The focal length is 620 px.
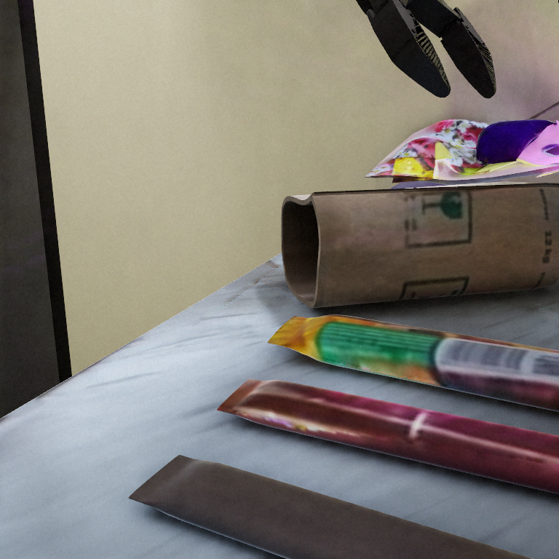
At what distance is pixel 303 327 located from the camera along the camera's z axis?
259mm

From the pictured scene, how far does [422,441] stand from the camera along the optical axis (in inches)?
6.84

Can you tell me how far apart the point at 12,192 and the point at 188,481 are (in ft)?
1.645

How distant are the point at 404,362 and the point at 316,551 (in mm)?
102

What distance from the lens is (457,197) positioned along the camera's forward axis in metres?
0.311

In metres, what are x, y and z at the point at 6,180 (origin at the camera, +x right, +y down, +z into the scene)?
(-0.254, -0.092, 0.575)

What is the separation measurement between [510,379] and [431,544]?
0.090m

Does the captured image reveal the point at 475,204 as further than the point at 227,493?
Yes

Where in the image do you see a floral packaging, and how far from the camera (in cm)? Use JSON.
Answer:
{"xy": [448, 160], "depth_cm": 73.1}

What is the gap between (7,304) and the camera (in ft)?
1.955

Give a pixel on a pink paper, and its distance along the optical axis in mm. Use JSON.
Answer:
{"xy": [544, 158], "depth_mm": 689}

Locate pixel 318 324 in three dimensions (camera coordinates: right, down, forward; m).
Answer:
(0.016, 0.018, 0.253)

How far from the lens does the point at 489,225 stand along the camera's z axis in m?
0.313

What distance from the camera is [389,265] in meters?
0.301

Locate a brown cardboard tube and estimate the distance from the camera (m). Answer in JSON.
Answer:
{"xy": [387, 260], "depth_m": 0.300}

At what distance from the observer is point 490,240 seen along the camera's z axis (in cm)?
31.4

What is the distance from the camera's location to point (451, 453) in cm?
17.0

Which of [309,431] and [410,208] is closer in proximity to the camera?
[309,431]

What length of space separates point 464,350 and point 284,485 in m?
0.097

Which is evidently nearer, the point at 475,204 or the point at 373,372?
the point at 373,372

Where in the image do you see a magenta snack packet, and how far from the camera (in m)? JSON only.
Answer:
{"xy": [437, 447], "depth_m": 0.172}
